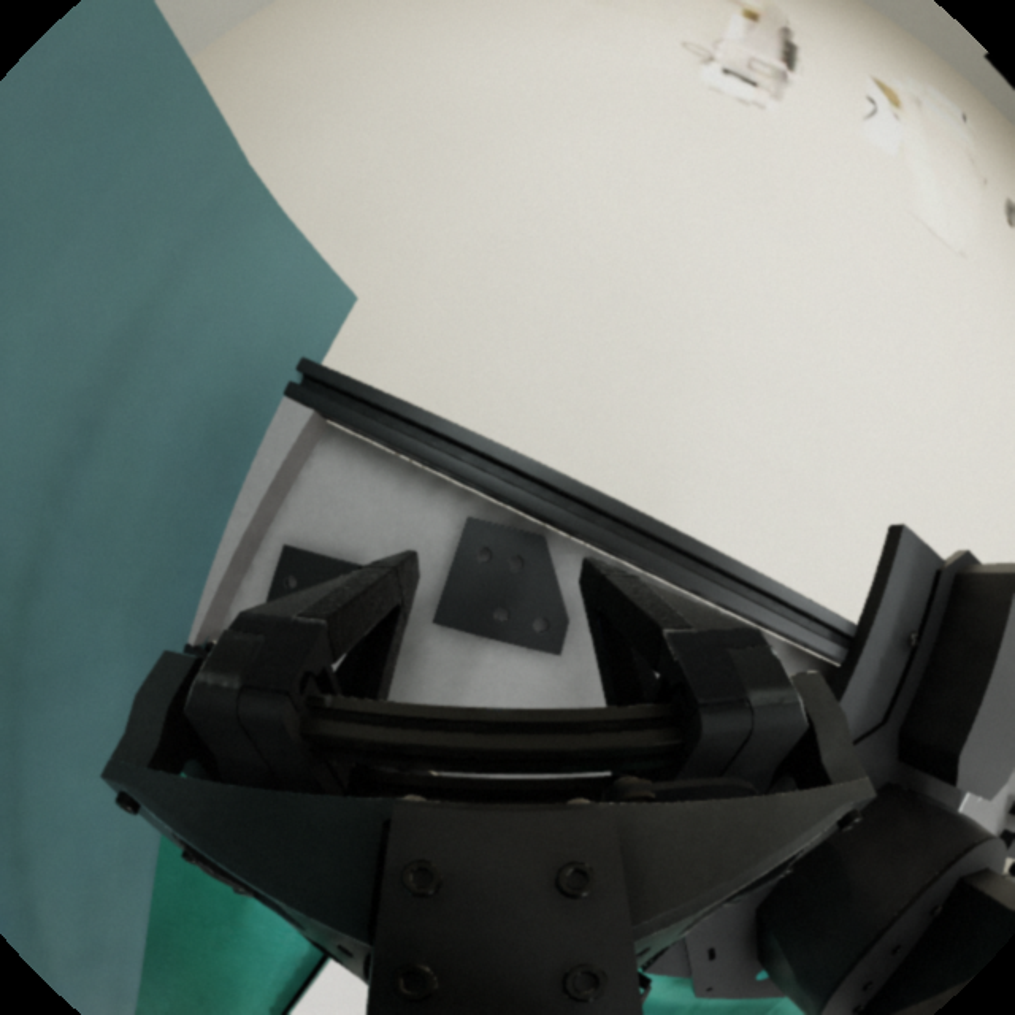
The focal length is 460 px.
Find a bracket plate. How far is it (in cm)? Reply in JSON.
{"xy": [520, 600], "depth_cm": 19.1}
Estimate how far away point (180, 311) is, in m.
0.124
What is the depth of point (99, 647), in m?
0.129
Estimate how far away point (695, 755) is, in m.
0.072
